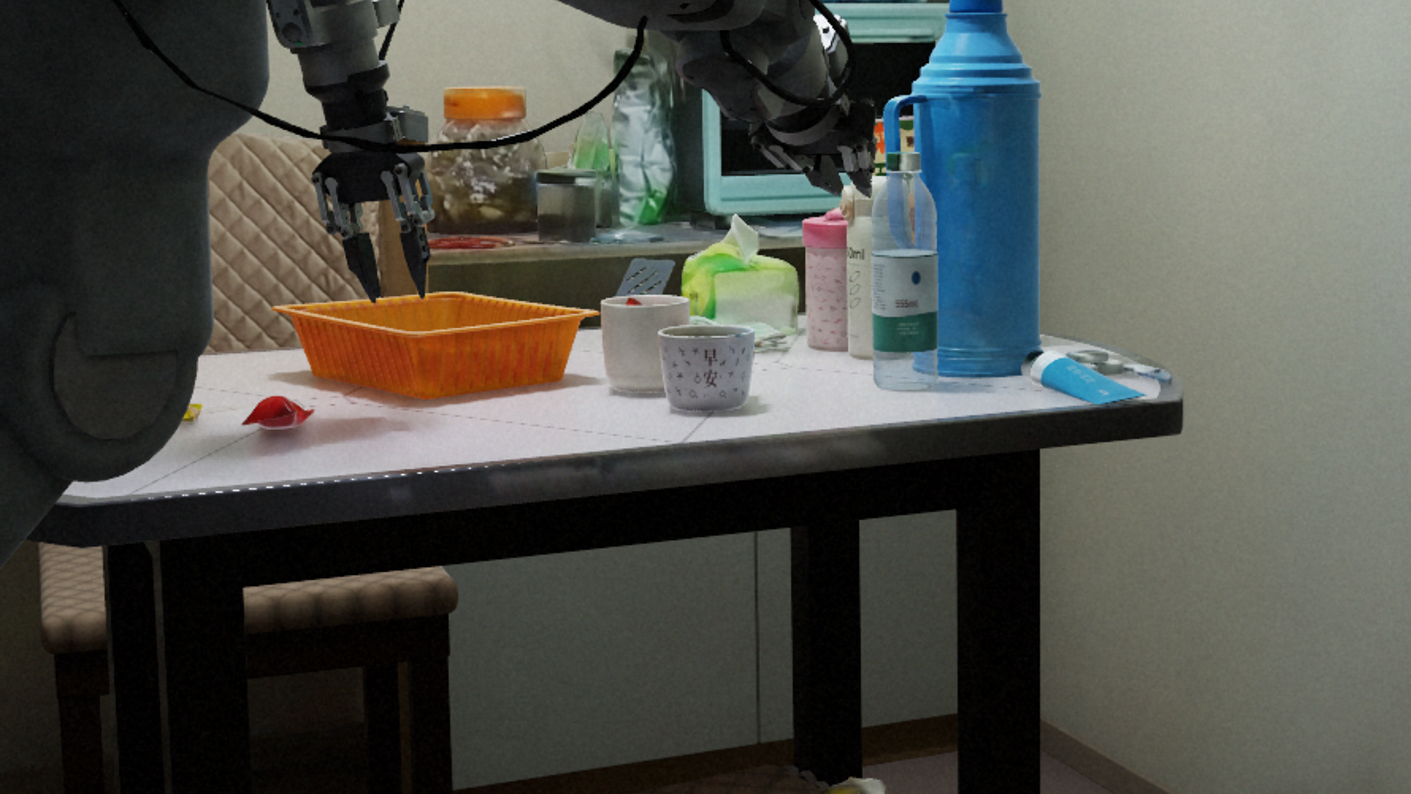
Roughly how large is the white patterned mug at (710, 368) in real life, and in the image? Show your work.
Real span: about 7.8 cm
Edge pixels: (661, 368), (753, 368)
Apparent span = 753 - 661 = 92 px
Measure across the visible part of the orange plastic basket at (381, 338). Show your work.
Real span: about 26.3 cm
Edge pixels: (306, 356), (576, 333)
Apparent span = sqrt((576 - 306)^2 + (356 - 333)^2) = 271 px
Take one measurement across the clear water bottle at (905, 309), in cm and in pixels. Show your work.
Real span: about 19.8 cm
Edge pixels: (905, 171), (905, 391)
Apparent span = 391 - 171 = 220 px
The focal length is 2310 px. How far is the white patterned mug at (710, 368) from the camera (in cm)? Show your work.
Distance from the camera = focal length * real span / apparent span = 2310 * 7.8 / 92 = 195.8 cm
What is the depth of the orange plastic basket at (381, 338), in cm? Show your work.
Distance from the camera = focal length * real span / apparent span = 2310 * 26.3 / 271 = 224.2 cm
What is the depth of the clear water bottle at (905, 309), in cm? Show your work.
Distance from the camera = focal length * real span / apparent span = 2310 * 19.8 / 220 = 207.9 cm
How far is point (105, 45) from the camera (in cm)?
139.6
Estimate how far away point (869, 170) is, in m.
1.711
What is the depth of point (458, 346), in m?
2.048
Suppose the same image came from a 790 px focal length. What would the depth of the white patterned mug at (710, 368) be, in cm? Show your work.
Distance from the camera = focal length * real span / apparent span = 790 * 7.8 / 92 = 67.0 cm
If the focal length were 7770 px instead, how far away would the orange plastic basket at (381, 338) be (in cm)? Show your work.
Distance from the camera = focal length * real span / apparent span = 7770 * 26.3 / 271 = 754.1 cm
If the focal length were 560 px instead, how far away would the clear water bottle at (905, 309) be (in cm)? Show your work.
Distance from the camera = focal length * real span / apparent span = 560 * 19.8 / 220 = 50.4 cm
